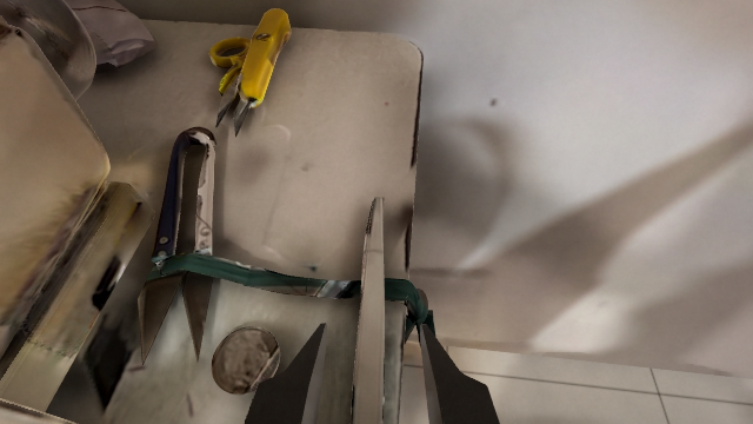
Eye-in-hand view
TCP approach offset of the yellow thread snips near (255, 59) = 13 centimetres
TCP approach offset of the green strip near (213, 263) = 2 centimetres
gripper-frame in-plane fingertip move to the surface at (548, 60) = right 15 centimetres; up 8 centimetres
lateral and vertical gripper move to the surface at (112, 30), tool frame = left 17 centimetres; up 10 centimetres
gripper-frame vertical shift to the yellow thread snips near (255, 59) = up 8 centimetres
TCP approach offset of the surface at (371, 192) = 6 centimetres
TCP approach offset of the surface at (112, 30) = 16 centimetres
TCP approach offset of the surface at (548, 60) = 25 centimetres
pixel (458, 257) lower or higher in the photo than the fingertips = higher
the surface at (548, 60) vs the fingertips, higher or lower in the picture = higher
